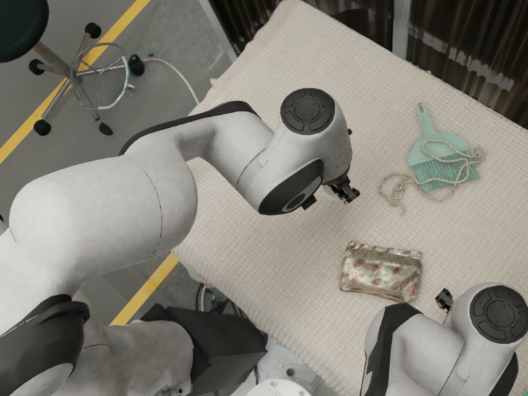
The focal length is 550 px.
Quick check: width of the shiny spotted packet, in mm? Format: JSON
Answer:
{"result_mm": 96}
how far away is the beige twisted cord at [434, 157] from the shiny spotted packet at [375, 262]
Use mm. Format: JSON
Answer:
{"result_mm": 242}
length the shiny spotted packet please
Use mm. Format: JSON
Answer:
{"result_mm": 153}
